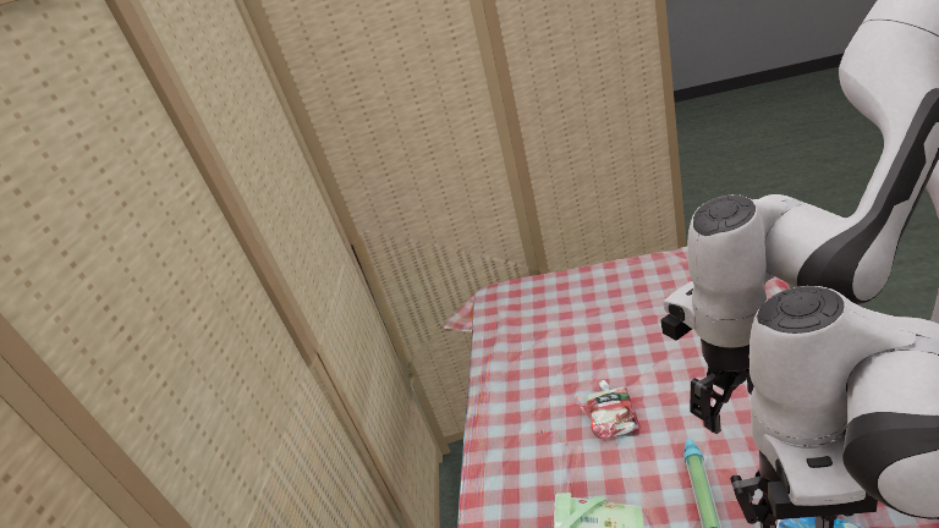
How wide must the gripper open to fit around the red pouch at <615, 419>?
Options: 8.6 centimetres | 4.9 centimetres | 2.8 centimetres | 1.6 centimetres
8.6 centimetres
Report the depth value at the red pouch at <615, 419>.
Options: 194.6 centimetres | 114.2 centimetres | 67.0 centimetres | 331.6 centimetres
114.2 centimetres
